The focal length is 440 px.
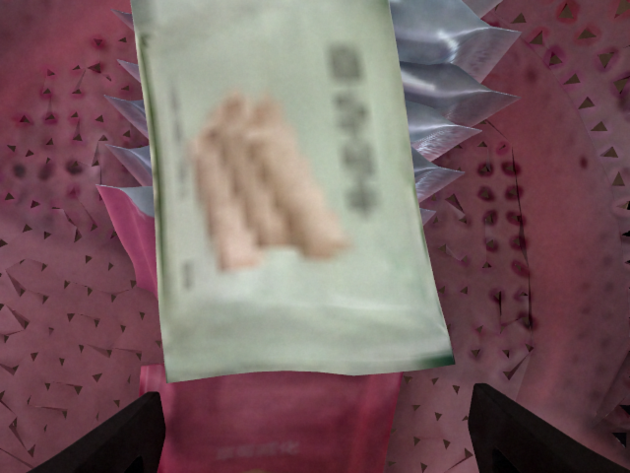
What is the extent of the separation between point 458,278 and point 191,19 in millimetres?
110

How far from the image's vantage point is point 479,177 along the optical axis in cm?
15.1

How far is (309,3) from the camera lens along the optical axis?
0.286ft

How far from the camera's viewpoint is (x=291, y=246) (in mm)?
86

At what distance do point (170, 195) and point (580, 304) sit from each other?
137 mm

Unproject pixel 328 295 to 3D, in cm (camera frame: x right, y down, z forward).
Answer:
(0.3, 1.1, 8.4)

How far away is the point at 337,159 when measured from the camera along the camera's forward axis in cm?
8.8

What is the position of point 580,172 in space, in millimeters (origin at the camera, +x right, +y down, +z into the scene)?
(92, -22, 152)

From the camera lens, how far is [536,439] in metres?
0.079

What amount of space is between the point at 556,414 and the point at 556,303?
3.6cm

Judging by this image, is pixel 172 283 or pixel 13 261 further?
pixel 13 261

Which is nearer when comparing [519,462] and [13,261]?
[519,462]

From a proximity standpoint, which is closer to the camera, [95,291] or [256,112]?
[256,112]

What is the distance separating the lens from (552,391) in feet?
0.482

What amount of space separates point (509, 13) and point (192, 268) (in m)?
0.142

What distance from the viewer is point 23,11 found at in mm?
154

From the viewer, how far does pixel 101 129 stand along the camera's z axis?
0.492 ft
